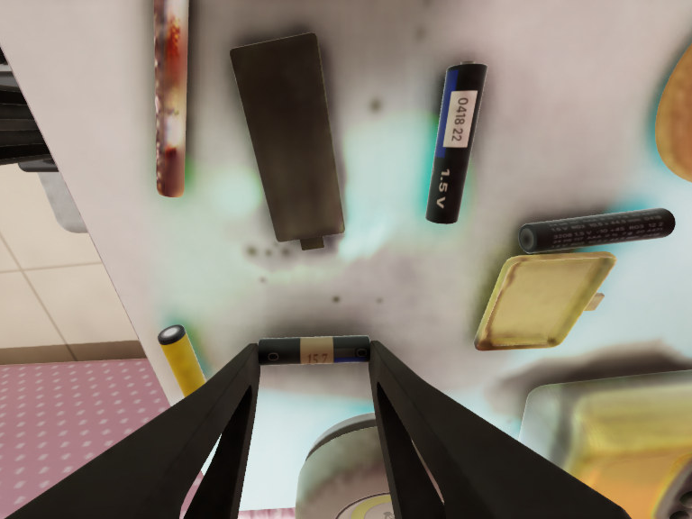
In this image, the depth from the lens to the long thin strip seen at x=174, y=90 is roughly 7.6 cm.
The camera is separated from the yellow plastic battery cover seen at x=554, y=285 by 11.2 cm.
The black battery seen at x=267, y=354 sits 10.8 cm from the camera.
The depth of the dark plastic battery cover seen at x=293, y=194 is 9.4 cm.
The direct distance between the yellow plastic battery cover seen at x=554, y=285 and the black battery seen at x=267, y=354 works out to 10.8 cm.
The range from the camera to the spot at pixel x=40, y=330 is 94.9 cm.
